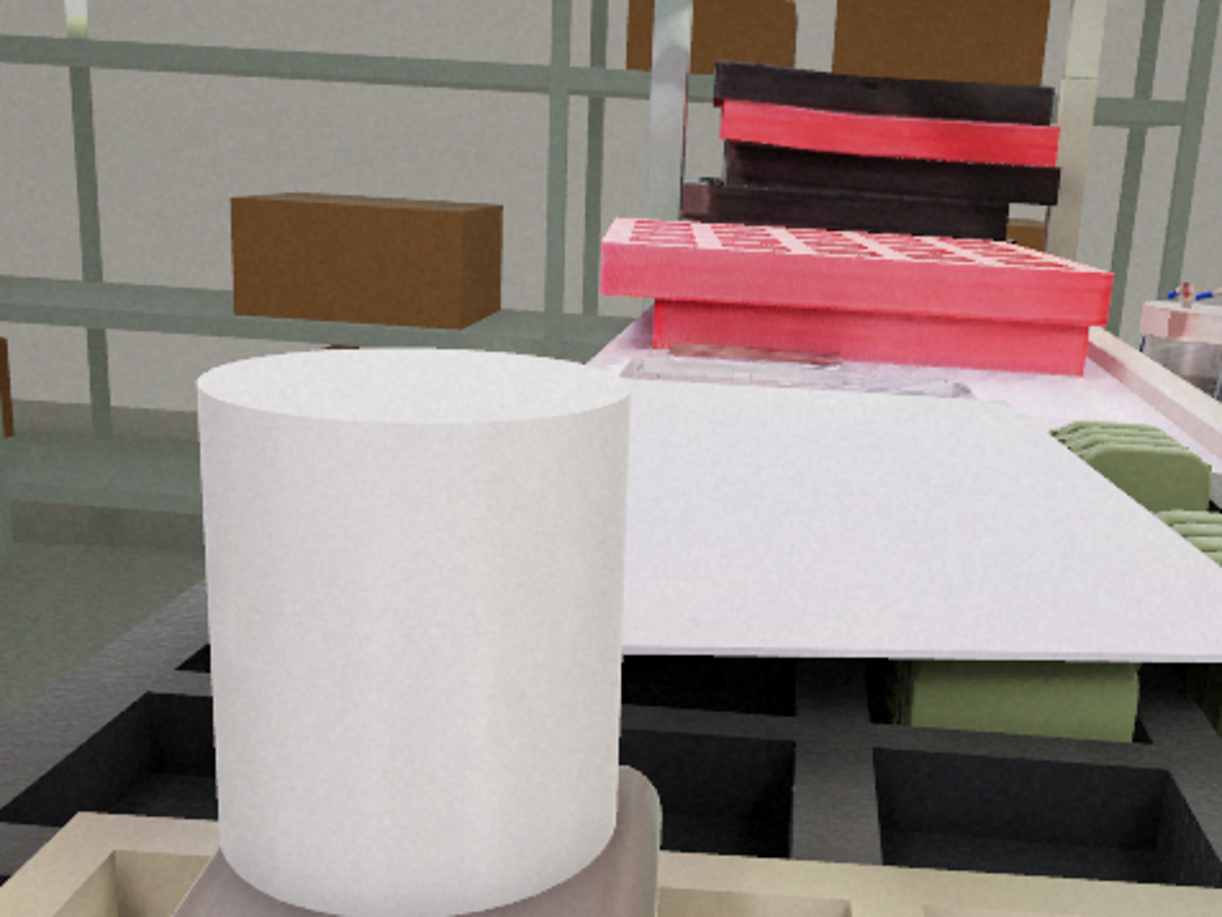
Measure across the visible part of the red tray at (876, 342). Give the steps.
Actual span ≈ 33.4 cm
Opposite edges: (654, 323), (1085, 351)
Apparent span = √((1085 - 654)² + (351 - 323)²) = 432 px
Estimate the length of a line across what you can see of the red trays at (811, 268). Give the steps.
Actual span ≈ 38.7 cm
Opposite edges: (601, 255), (1111, 287)
Apparent span = √((1111 - 601)² + (287 - 255)²) = 511 px
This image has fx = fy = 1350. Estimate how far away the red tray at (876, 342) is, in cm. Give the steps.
Distance = focal length · actual span / apparent span = 1350 · 33.4 / 432 = 104.4 cm
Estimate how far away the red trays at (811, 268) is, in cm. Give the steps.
Distance = focal length · actual span / apparent span = 1350 · 38.7 / 511 = 102.2 cm
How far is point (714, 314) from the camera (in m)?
1.051
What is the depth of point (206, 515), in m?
0.134
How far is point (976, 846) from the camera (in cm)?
28.6
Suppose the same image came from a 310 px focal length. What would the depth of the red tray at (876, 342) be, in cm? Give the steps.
Distance = focal length · actual span / apparent span = 310 · 33.4 / 432 = 24.0 cm
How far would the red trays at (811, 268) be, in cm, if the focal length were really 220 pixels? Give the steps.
Distance = focal length · actual span / apparent span = 220 · 38.7 / 511 = 16.7 cm
